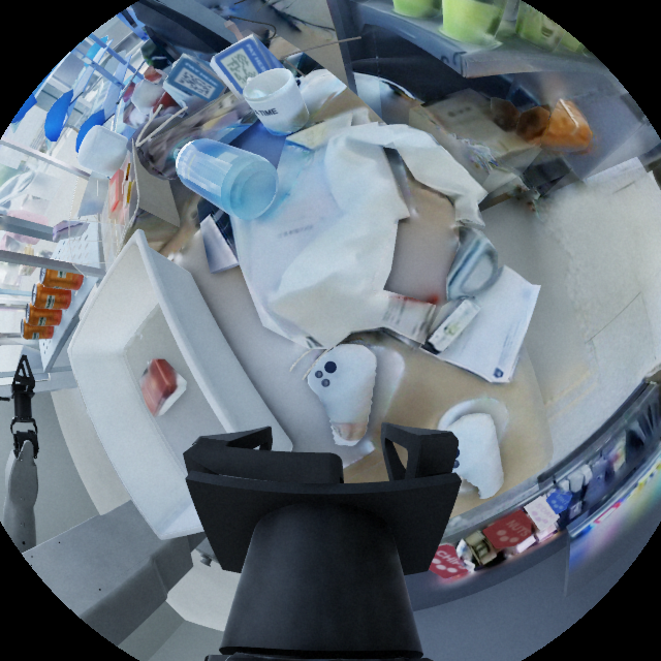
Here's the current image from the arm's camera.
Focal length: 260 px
The blue display stand located at (121, 130) is at a depth of 43.3 cm.
Weighing the white mug located at (269, 100) against the spot at (97, 322) for camera distance, the nearer is the white mug located at (269, 100).
Comparing the white controller located at (345, 367) and the spot at (492, 144), the smaller distance from the camera belongs to the white controller located at (345, 367).
From the viewpoint of this photo, the white plastic bag located at (318, 301) is 29.7 cm away.
Measured from the camera, the spot at (94, 280) is 40.3 cm away.
The camera is separated from the spot at (363, 348) by 29.3 cm.
Along the camera's viewing axis, the spot at (117, 266) is 26.0 cm out.
